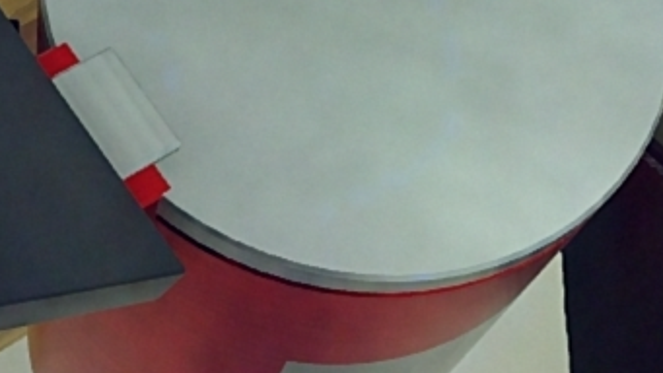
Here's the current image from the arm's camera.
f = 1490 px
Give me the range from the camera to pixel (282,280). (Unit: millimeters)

91 mm

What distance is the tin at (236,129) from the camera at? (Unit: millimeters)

92 mm

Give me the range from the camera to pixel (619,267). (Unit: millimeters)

110 mm

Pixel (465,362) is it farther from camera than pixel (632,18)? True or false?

true

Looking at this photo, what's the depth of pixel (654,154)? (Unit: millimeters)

108 mm

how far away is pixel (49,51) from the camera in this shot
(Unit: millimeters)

91 mm

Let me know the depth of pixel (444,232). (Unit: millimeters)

91 mm

